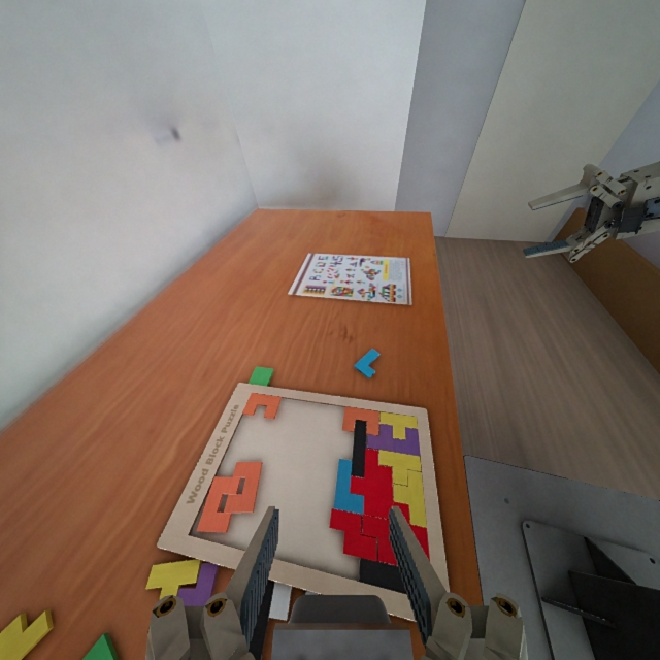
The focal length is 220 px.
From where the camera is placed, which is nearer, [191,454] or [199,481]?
[199,481]

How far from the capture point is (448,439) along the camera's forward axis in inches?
10.37

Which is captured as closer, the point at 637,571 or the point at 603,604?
the point at 603,604

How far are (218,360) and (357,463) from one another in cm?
26.6

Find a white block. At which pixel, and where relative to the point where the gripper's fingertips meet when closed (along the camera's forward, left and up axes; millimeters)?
(278, 593), offset (39, 46, -102)

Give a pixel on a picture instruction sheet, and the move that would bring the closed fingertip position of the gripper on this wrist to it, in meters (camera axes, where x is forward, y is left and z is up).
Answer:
(370, 272), offset (0.344, -0.090, 0.255)

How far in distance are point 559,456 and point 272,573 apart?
1196 millimetres

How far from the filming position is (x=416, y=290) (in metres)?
0.449

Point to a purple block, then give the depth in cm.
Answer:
[410,436], 26.0 cm

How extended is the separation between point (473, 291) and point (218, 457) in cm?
175.2

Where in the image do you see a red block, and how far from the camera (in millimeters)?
[387, 494], 224 millimeters

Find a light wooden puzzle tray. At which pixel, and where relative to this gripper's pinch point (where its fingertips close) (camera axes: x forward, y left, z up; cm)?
(285, 449), offset (11.3, 5.6, -1.8)

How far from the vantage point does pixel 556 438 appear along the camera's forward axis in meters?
0.897

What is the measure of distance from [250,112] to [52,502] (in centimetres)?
90.5

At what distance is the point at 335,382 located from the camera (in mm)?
323

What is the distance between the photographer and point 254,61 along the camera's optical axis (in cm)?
54.8

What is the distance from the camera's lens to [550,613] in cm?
43.4

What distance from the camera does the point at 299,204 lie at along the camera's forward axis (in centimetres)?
78.2

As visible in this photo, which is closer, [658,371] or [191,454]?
[191,454]

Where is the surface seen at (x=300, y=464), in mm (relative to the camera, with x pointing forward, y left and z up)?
(251, 34, -155)

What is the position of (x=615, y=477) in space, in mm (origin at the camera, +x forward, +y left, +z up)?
(802, -1051, -545)

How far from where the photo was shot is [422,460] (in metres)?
0.243
